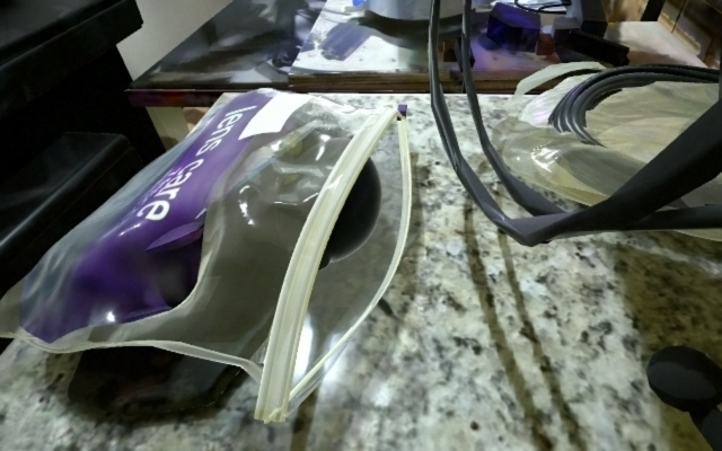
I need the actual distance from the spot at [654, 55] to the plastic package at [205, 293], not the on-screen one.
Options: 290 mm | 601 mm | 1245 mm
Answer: 601 mm
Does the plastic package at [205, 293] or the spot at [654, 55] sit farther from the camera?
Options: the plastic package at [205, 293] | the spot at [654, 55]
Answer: the spot at [654, 55]
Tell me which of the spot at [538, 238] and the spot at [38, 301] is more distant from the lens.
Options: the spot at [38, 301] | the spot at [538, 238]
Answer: the spot at [38, 301]
